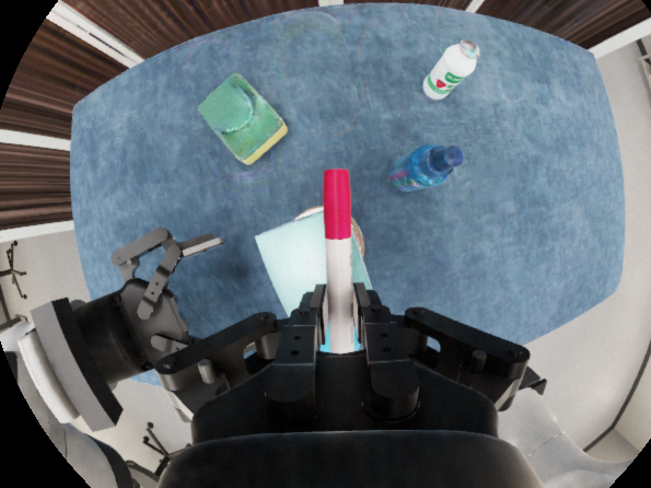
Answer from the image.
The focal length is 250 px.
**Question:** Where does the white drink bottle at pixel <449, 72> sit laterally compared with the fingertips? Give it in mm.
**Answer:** Best guess: 116 millimetres to the right.

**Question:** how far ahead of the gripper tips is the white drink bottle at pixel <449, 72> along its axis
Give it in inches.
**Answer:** 3.7 inches in the pointing direction.

